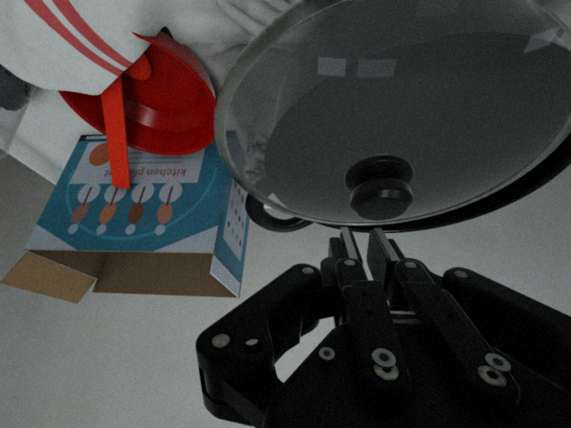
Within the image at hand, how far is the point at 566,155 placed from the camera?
0.779ft

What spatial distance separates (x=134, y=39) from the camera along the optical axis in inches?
9.03

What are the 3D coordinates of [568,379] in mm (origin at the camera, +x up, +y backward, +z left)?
(-46, -81, -79)

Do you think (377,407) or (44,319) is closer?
(377,407)

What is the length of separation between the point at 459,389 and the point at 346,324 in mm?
34

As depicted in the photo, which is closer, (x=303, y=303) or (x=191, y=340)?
(x=303, y=303)

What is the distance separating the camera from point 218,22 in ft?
0.804

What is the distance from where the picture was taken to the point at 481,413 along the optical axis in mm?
68

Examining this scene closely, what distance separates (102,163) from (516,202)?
2.564 ft

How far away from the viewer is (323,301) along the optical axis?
12.1 cm

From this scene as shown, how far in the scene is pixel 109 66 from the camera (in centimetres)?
24.9

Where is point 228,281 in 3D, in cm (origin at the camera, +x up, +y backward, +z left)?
(-8.3, -35.4, 6.9)

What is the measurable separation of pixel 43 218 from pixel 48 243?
0.038 metres

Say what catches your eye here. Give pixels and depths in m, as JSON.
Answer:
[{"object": "red kitchen utensil", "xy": [117, 132], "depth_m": 0.305}]

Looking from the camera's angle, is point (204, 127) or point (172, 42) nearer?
point (172, 42)

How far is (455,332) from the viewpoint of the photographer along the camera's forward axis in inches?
3.25

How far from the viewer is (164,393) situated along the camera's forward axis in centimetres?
48.7

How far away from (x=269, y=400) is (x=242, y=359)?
1.2 cm
